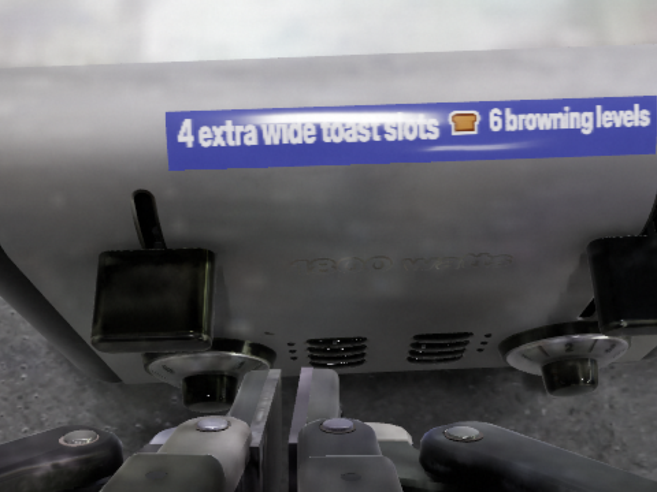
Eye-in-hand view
Looking at this photo, what's the depth of the spot at column 539, row 235? Reply in plain English. -> The camera is 0.24 metres from the spot at column 539, row 235.
Need to know the nearer one: the spot at column 418, row 336 or the spot at column 382, row 18. Reply in plain English. -> Going with the spot at column 382, row 18.
How far apart are the spot at column 418, row 336 and the spot at column 360, row 235 in real space, point to point? Reply in plain English. -> 0.10 metres or so.
What's the straight distance from the spot at column 14, row 338 over to the spot at column 330, row 384? Reply in plain English. -> Around 0.27 metres, point to point.
